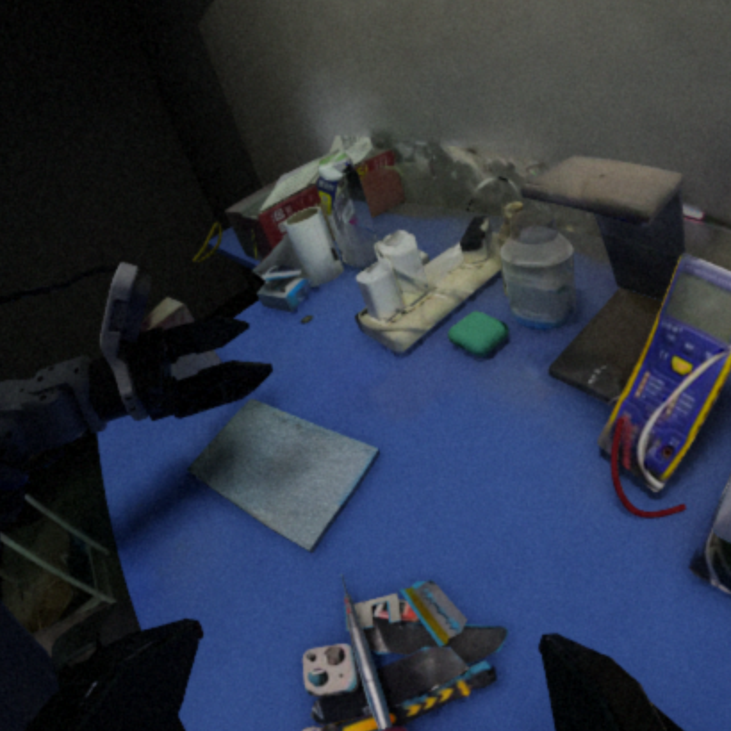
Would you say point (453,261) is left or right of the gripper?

Going by the photo, right.

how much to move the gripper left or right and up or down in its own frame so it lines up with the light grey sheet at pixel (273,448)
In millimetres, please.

To line the gripper up with the light grey sheet at pixel (273,448) in its own frame, it should move 112 millimetres left and 47 millimetres down.

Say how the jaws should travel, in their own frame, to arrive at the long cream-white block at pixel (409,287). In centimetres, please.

The gripper should go 1.1 centimetres right, 9.6 centimetres up and 33.3 centimetres forward.

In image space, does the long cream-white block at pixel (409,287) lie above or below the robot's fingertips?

The long cream-white block at pixel (409,287) appears above the robot's fingertips in the frame.

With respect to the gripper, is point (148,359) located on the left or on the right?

Left, that's it.

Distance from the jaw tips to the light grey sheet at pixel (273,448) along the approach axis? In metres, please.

0.262 metres in the pointing direction.

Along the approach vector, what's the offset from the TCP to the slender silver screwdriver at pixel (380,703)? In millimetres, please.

That'd be 63 millimetres.

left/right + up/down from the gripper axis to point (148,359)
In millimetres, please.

The alignment correction needed for point (148,359) in the gripper's frame is 174 millimetres left and 45 millimetres up.

